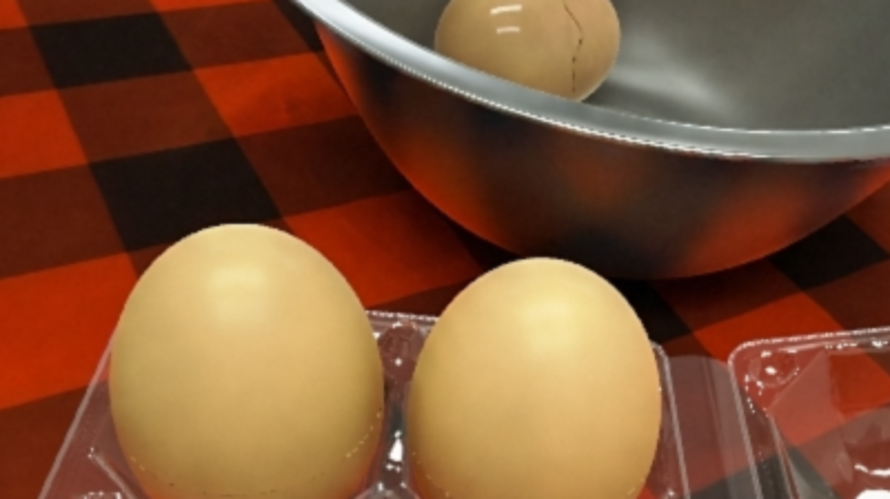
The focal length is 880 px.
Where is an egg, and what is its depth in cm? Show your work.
Pixel: (207, 411)
Edges: (108, 382), (383, 382)
Apparent span = 383 - 108 = 275 px
True span: about 4.1 cm
Distance = focal length * true span / apparent span = 880 * 4.1 / 275 = 13.1 cm
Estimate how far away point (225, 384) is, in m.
0.125
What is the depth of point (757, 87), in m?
0.292
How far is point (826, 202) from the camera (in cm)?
18.9
